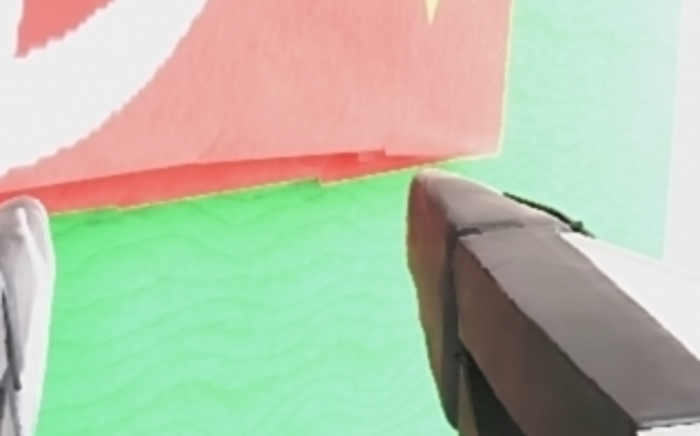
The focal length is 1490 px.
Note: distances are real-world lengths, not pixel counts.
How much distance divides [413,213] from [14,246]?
1.67 inches

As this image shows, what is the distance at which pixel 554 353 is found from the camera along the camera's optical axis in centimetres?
10.8

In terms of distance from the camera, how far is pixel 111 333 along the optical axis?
249mm

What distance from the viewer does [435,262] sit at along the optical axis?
0.148 metres

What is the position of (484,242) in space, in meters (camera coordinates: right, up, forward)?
(0.012, -0.002, 0.137)

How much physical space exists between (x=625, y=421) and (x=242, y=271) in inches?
7.71

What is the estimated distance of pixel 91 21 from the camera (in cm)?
19.8

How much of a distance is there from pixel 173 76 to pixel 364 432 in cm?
14.8

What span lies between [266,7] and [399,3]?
0.170 feet

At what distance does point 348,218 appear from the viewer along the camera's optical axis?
0.326 metres

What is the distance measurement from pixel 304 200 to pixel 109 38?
0.109 metres

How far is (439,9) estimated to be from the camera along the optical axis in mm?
306

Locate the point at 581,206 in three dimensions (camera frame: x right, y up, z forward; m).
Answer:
(0.072, 0.004, 0.477)

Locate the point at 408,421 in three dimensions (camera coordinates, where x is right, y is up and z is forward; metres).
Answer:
(0.014, -0.049, 0.368)

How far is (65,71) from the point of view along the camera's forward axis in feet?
0.636

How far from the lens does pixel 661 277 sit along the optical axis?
123 mm

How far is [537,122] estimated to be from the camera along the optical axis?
0.431 m

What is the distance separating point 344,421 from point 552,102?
145 mm
